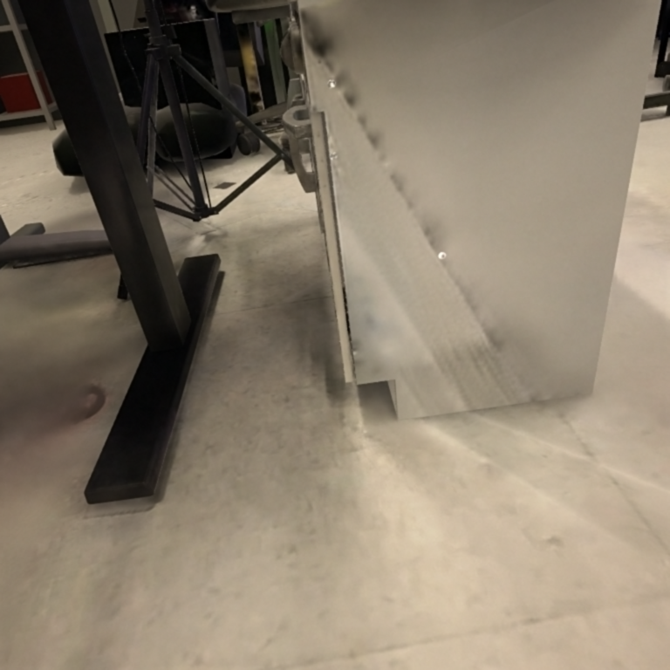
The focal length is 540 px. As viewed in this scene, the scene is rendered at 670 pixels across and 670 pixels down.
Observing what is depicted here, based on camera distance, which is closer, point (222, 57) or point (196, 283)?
point (196, 283)

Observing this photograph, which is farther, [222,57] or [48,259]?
[222,57]

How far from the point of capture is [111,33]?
1824mm

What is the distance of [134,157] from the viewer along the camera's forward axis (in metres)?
0.691

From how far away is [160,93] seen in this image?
6.143ft

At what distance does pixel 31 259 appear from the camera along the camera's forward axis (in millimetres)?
1246

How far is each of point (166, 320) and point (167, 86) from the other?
1.916ft

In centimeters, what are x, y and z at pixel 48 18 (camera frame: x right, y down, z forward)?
(-29.6, -32.7, 55.5)

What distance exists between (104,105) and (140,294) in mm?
237

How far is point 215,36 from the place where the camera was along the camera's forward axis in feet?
6.254

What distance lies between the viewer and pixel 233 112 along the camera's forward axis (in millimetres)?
1141

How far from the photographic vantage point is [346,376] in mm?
603

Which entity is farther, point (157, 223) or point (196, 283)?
point (196, 283)

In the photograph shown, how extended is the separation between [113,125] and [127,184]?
0.224ft

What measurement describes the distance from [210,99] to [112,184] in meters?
1.322

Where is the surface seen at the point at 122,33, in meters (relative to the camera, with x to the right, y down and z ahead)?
(-0.716, -1.015, 1.807)

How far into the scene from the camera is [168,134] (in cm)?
169.6
